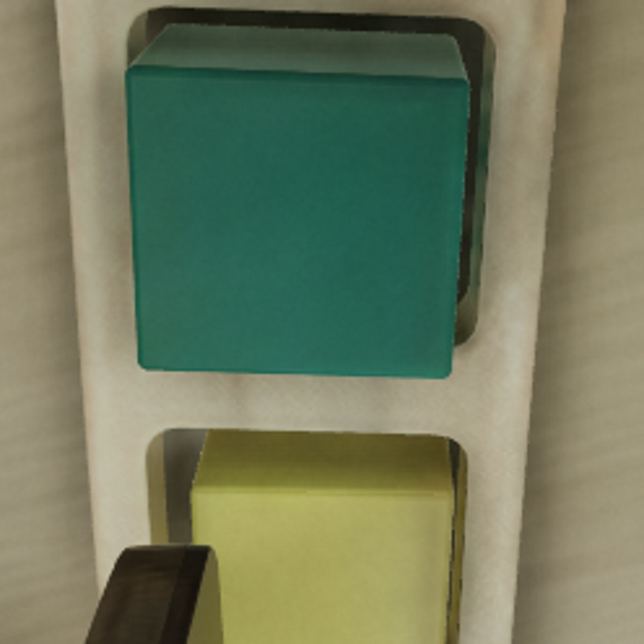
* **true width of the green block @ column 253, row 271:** 34 mm
